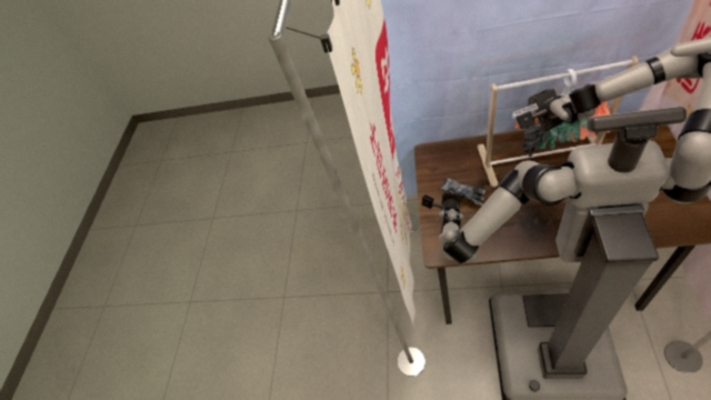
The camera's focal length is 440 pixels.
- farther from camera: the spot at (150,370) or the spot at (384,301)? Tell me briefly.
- Looks like the spot at (150,370).
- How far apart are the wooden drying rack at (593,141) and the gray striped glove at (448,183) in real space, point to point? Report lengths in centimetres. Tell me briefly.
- Approximately 61 centimeters.
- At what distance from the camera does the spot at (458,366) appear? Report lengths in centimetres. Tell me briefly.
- Around 210 centimeters.
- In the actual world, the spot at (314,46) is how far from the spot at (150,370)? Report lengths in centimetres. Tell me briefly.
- Somewhere around 231 centimeters.
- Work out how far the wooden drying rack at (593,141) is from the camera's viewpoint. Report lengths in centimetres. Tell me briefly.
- Depth: 176 centimeters.
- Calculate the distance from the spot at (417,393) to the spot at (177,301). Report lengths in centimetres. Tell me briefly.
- Approximately 152 centimeters.
